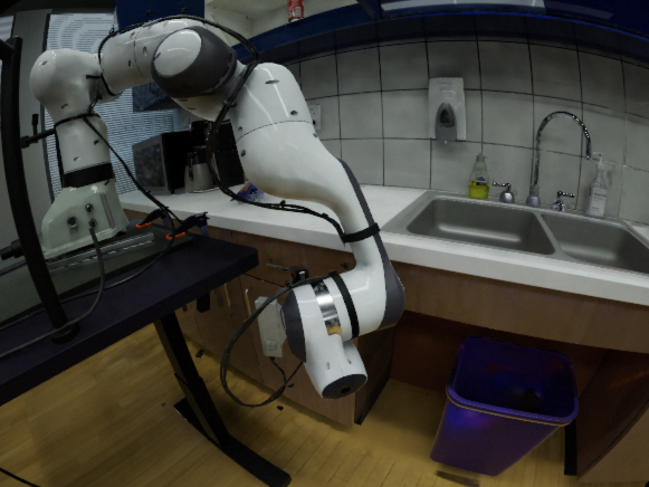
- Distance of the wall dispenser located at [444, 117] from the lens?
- 840mm
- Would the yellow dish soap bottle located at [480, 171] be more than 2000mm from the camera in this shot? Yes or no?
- no
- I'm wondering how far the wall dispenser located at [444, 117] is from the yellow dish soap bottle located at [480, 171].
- 223mm
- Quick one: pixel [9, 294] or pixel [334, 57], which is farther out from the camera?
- pixel [334, 57]
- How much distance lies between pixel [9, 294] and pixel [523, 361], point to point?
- 1286mm
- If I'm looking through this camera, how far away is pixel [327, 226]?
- 666mm
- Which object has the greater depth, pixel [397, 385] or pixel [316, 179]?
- pixel [397, 385]
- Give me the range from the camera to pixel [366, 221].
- 372mm
